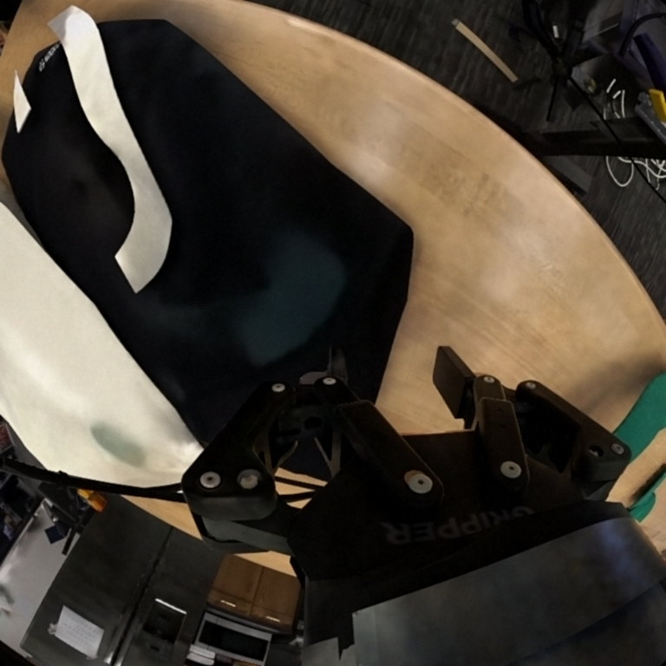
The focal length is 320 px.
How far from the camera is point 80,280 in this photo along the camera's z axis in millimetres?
182

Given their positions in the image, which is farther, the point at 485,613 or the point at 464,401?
the point at 464,401

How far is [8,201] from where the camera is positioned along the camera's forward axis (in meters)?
0.154

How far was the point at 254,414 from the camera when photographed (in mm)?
96

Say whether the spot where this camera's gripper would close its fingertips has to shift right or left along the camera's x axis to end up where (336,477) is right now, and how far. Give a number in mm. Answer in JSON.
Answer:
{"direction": "left", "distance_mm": 29}

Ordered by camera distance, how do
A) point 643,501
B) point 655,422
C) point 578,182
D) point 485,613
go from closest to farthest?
point 485,613
point 655,422
point 643,501
point 578,182

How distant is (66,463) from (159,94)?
1.102 ft

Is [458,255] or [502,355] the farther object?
[502,355]

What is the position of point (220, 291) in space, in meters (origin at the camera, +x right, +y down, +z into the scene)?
(-0.062, -0.023, 0.170)

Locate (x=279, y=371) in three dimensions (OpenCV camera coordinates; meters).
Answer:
(-0.033, 0.024, 0.194)

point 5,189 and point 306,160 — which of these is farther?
point 5,189

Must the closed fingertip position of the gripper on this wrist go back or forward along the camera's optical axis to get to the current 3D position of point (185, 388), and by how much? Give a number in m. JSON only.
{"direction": "forward", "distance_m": 0.048}

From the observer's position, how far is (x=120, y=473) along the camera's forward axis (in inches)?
9.89

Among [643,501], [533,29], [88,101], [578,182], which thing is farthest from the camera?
[578,182]

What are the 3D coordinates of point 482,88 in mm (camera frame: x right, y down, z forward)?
(529, -864, 823)

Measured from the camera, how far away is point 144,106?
0.396ft

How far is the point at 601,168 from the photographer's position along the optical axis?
84.9cm

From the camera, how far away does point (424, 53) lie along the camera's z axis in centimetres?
79.5

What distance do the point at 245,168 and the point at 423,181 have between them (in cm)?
8.9

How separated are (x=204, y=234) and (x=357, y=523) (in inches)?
5.92

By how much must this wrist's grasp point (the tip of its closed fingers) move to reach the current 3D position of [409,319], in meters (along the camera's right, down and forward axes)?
(0.016, -0.022, 0.018)

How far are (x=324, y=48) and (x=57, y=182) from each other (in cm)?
19.0

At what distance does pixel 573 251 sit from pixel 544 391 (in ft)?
0.328

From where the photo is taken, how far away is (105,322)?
0.643 ft

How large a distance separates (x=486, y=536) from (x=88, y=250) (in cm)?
24.1

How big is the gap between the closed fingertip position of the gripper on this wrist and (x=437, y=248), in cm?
6.5

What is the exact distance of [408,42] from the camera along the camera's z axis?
781mm
